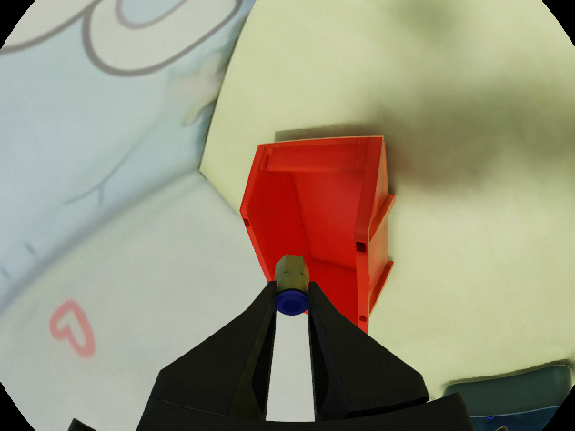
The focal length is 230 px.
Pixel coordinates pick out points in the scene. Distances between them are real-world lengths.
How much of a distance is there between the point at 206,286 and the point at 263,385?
210 mm

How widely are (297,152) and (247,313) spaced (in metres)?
0.127

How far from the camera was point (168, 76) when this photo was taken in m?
0.175

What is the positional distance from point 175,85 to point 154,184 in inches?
5.64

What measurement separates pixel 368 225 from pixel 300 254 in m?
0.139

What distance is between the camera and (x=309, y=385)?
0.237 m

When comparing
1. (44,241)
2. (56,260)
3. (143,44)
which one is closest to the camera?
(143,44)

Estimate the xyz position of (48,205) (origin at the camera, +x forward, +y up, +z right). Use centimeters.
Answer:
(13.8, 0.9, -23.6)

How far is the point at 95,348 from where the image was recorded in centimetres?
16.3

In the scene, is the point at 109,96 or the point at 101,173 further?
the point at 101,173

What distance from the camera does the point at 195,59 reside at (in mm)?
180

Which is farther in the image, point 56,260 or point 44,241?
point 56,260

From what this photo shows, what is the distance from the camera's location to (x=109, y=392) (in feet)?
0.472

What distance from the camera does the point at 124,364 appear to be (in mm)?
172

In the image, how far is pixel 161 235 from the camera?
27.2cm

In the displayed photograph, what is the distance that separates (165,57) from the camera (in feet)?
0.508

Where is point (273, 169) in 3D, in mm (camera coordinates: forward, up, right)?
(180, 37, -11)
